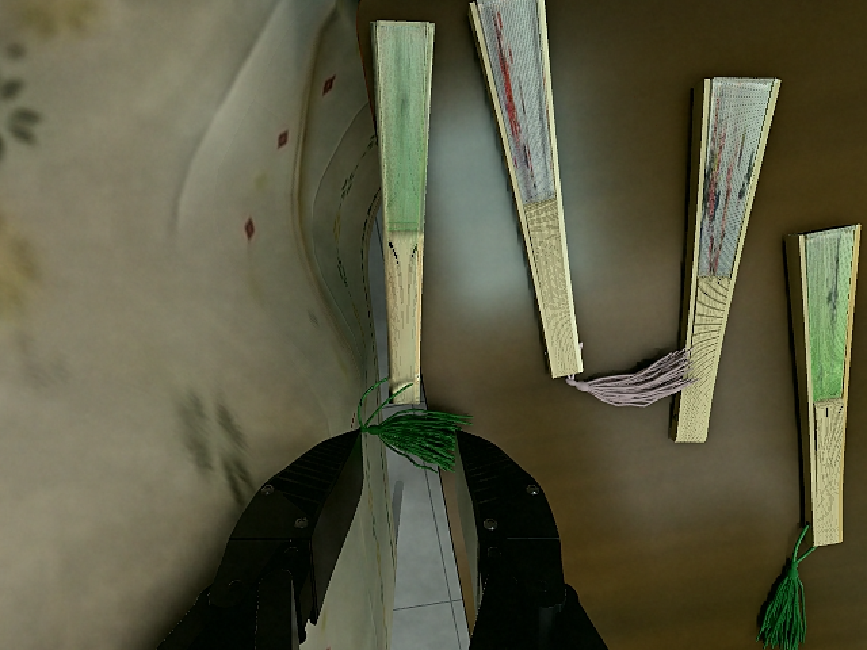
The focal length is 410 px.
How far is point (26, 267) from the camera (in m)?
0.130
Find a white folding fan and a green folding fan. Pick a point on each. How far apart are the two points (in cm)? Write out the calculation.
White folding fan: at (740, 102), depth ≈ 21.7 cm
Green folding fan: at (405, 68), depth ≈ 21.3 cm
Gap in the image plane ≈ 17.9 cm
Depth gap = 21.7 - 21.3 = 0.4 cm
Distance = sqrt(gap in the image plane^2 + depth gap^2) = sqrt(17.9^2 + 0.4^2) = 17.9 cm
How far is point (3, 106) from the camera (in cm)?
12.6
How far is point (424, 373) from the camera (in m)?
0.256
